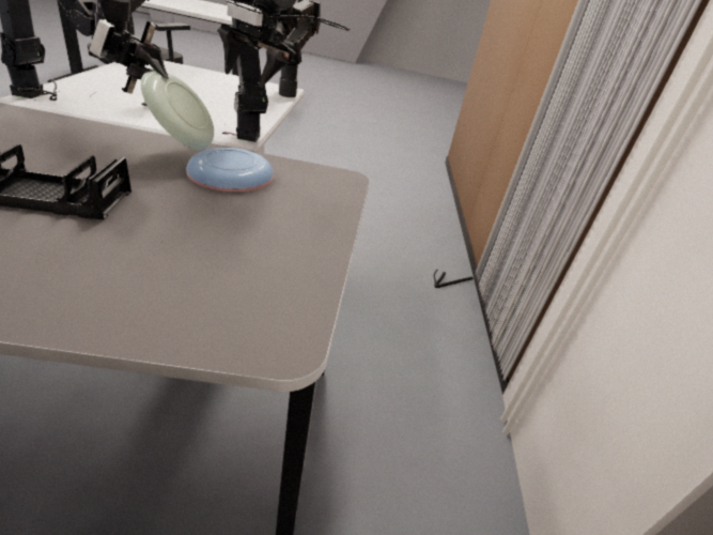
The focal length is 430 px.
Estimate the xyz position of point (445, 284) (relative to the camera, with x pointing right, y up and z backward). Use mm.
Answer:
(440, -81, -2107)

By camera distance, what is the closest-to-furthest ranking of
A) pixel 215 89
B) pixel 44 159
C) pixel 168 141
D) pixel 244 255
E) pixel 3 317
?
pixel 3 317
pixel 244 255
pixel 44 159
pixel 168 141
pixel 215 89

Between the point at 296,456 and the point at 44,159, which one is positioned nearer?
the point at 296,456

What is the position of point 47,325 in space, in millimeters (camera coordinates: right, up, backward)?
(-413, -77, -620)

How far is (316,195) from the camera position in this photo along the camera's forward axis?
3.462ft

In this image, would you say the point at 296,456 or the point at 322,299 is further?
the point at 296,456

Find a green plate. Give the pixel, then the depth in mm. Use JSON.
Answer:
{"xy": [170, 113], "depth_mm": 966}

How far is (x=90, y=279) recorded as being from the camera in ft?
2.311

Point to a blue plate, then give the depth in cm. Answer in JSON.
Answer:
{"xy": [218, 169], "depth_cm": 100.4}

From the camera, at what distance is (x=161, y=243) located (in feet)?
2.646

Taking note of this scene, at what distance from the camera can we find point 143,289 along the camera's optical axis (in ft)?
2.307

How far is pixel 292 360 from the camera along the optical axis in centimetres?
62.7

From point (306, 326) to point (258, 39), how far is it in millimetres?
652

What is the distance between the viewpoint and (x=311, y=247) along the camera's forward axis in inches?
34.12

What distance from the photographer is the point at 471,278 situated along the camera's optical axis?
7.175 ft

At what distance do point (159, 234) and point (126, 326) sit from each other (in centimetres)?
24.1

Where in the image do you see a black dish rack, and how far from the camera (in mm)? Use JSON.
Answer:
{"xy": [47, 192], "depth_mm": 877}

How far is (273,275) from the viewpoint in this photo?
30.60 inches

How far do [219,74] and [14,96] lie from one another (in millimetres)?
708

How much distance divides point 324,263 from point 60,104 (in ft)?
3.171
